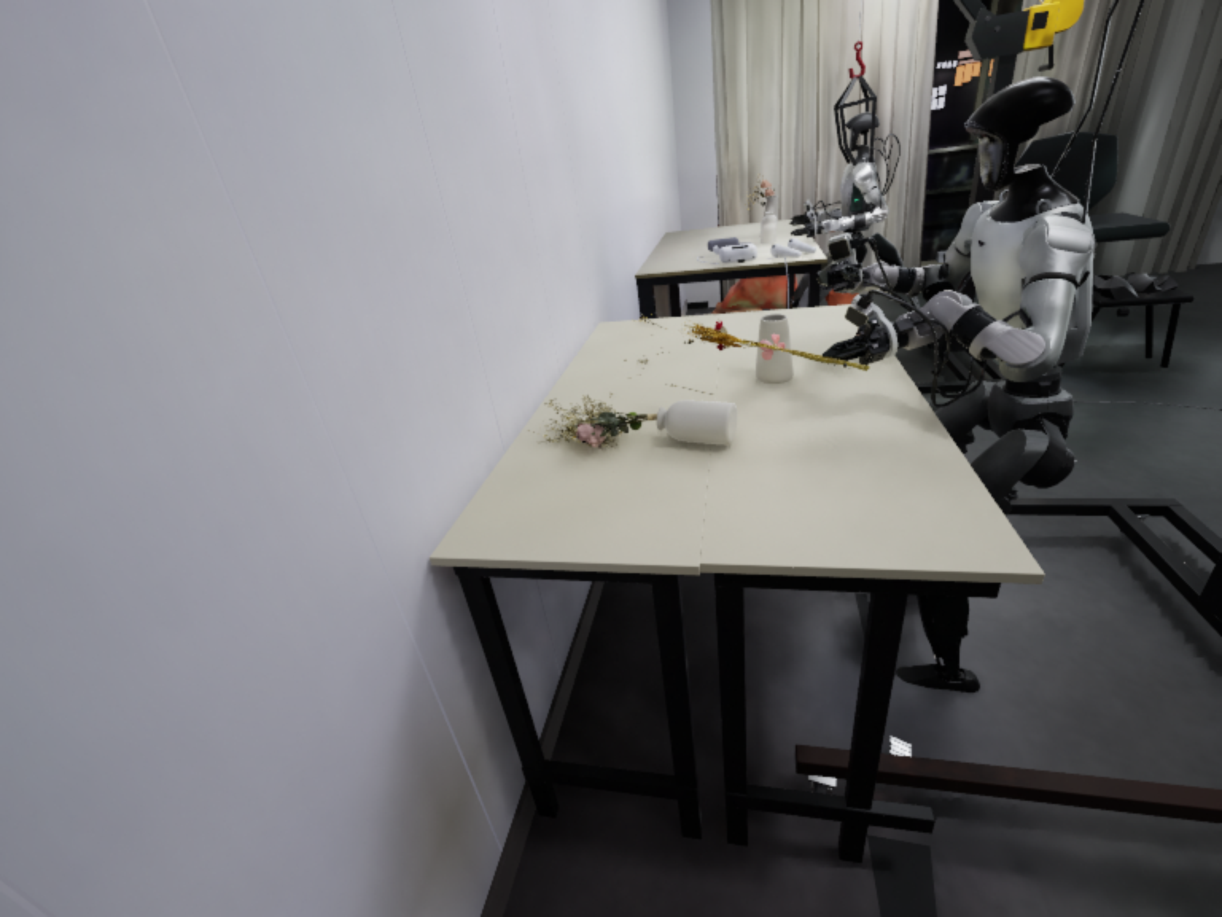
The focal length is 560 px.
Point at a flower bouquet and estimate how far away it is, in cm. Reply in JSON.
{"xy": [600, 424], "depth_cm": 104.7}
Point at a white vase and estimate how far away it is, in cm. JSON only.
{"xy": [702, 421], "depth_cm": 98.5}
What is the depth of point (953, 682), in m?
1.336
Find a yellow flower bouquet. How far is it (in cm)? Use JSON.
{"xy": [719, 336], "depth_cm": 102.9}
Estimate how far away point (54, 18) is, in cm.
39.3
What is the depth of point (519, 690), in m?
1.017
